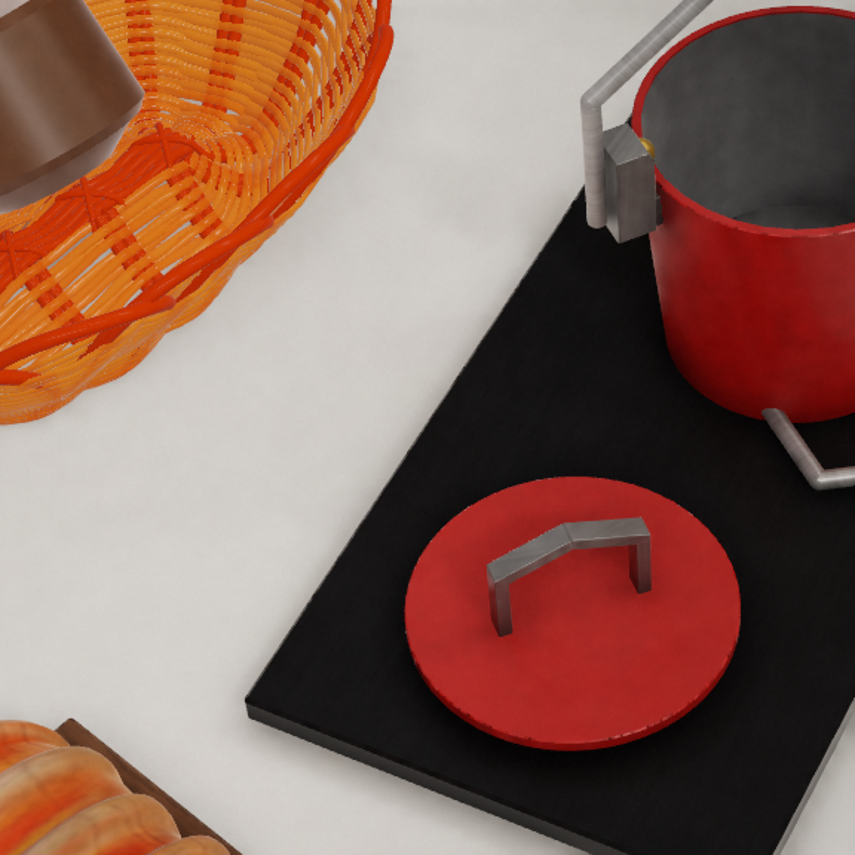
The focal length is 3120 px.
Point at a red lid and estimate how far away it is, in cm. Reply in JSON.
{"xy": [552, 622], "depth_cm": 61.3}
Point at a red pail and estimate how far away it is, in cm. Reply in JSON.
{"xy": [777, 275], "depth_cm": 60.8}
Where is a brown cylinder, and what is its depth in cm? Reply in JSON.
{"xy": [54, 107], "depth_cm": 67.5}
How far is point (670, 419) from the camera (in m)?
0.652
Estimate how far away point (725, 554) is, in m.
0.619
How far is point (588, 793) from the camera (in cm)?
59.4
